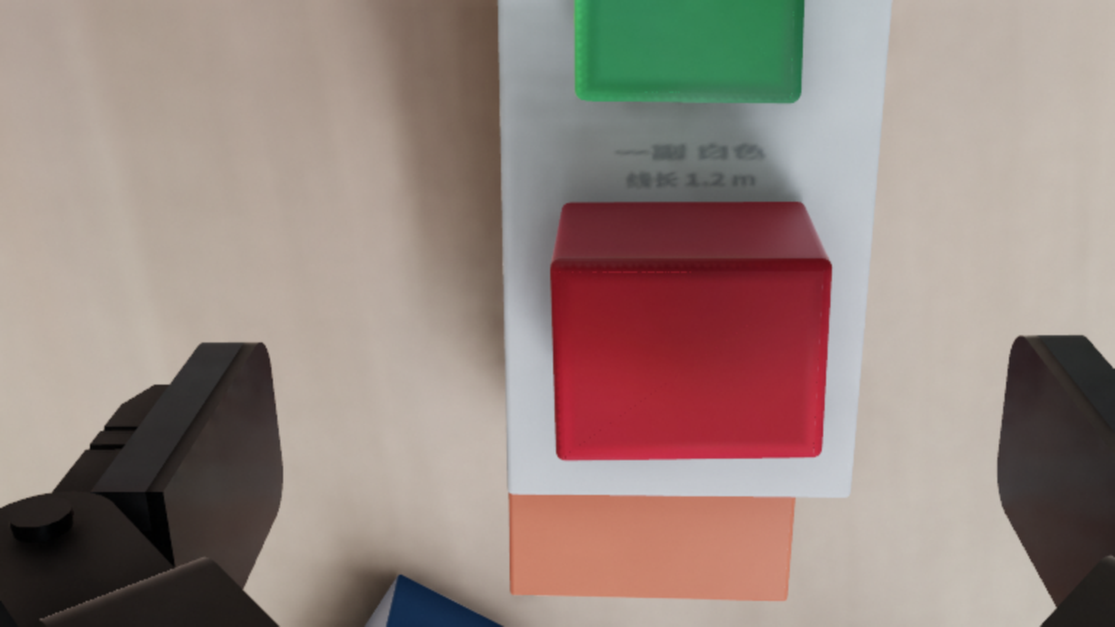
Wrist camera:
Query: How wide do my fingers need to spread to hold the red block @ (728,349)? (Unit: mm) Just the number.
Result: 38
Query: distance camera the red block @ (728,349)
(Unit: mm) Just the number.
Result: 180
